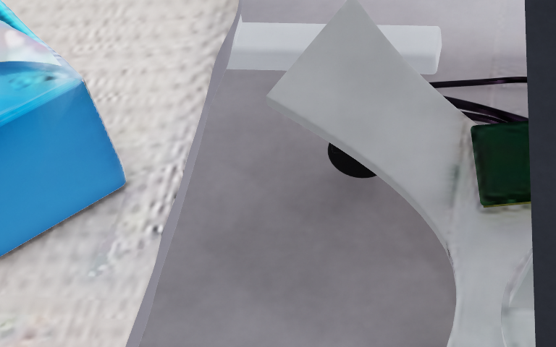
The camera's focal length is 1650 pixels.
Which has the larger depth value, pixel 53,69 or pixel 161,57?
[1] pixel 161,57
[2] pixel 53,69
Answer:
1
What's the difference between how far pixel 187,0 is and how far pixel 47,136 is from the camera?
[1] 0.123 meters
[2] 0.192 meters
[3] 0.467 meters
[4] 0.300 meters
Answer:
1
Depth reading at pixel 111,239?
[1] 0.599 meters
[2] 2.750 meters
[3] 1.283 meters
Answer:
1
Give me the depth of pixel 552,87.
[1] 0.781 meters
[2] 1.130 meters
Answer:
1
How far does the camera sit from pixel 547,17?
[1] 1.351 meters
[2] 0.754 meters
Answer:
2
